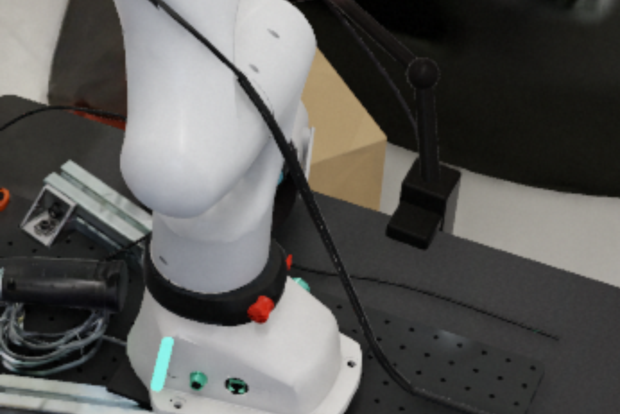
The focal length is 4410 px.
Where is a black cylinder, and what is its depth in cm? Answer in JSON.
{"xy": [90, 280], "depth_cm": 425.8}
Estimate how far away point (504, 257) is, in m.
4.43
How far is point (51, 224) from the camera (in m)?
4.37
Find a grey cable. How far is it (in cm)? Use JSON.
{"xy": [74, 345], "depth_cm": 422.9}
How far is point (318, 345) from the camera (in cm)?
415.7
